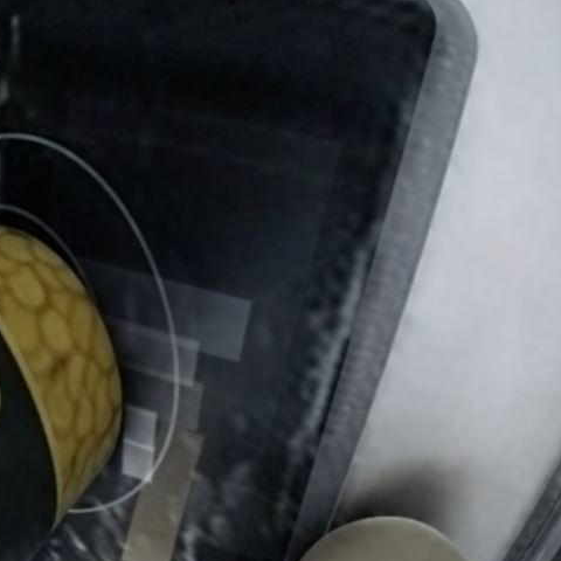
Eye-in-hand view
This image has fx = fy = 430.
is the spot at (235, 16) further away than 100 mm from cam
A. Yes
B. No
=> B.
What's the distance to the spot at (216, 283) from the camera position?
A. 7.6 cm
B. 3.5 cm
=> A.
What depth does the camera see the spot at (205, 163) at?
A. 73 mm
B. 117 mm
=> A.
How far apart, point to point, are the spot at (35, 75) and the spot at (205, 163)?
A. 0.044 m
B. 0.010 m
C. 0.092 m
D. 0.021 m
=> A.
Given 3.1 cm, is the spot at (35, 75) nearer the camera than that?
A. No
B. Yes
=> A.
